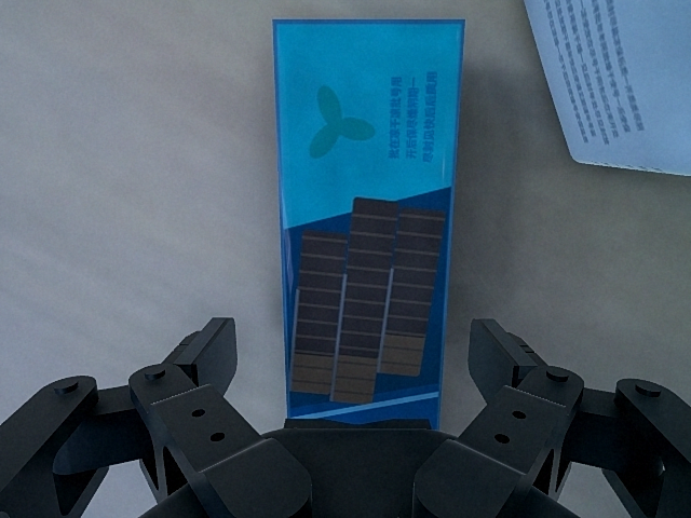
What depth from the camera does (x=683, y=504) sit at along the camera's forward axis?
73mm

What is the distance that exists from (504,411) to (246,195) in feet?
0.41

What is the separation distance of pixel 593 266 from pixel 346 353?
114mm

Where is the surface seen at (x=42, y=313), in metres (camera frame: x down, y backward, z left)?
(0.024, -0.176, 0.133)

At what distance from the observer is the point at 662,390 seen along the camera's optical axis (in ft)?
0.31

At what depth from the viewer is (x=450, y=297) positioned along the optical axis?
173 millimetres

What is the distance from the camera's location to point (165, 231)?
0.548ft

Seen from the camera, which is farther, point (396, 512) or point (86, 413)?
point (86, 413)

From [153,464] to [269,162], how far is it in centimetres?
11.0

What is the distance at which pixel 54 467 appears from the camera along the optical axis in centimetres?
9.3

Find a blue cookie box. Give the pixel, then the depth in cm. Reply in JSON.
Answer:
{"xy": [338, 237], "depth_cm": 12.4}

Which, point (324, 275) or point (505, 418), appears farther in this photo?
point (324, 275)

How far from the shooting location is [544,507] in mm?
63

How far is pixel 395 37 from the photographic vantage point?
0.11m

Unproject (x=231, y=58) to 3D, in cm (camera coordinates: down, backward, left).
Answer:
(-7.6, -15.1, 4.3)

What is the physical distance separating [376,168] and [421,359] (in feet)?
0.21

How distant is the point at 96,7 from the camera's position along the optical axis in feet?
0.48

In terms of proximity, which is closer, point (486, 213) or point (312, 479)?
point (312, 479)
